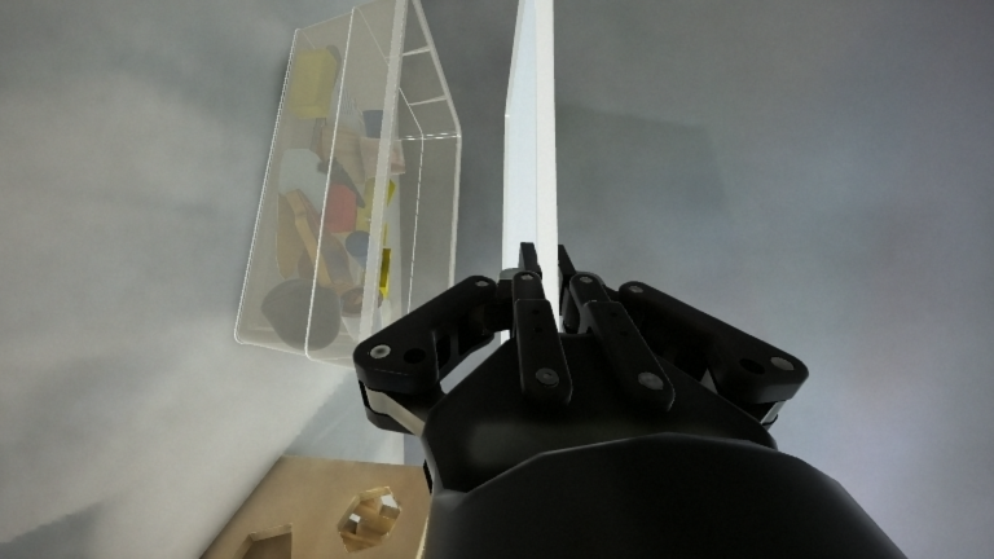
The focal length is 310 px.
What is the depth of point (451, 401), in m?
0.076
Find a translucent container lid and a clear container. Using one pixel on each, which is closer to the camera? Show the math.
Translucent container lid: pixel (539, 49), depth ≈ 17.0 cm
Clear container: pixel (343, 183), depth ≈ 22.6 cm
Comparison: 17.0 < 22.6
Closer: translucent container lid
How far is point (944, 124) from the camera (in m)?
0.417
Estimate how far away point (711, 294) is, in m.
0.464
